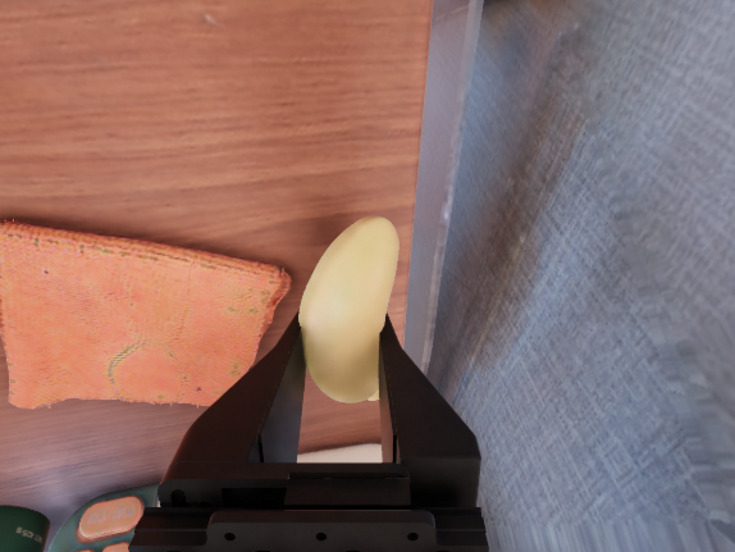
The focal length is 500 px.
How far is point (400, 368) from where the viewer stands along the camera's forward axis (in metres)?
0.16

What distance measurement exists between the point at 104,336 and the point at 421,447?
0.16m

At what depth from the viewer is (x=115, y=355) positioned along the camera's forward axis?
23.0 cm

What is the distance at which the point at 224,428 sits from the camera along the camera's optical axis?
0.14 metres

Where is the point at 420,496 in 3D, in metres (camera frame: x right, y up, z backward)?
(0.014, -0.057, -0.131)

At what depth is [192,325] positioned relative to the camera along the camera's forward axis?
225 mm

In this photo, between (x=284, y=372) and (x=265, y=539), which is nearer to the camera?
(x=265, y=539)

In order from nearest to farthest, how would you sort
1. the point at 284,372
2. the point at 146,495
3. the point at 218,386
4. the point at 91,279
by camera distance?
the point at 284,372, the point at 91,279, the point at 218,386, the point at 146,495

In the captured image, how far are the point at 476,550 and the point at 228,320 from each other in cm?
14.8

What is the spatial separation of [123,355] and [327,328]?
11.7 cm

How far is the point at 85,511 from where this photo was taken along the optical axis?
31.6 centimetres

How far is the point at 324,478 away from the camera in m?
0.12

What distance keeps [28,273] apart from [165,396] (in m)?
0.10

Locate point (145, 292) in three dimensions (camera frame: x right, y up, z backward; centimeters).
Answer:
(-9.1, -0.7, -20.4)

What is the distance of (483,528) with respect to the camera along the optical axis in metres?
0.12

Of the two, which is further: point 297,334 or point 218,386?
point 218,386

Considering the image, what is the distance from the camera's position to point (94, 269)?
0.19m
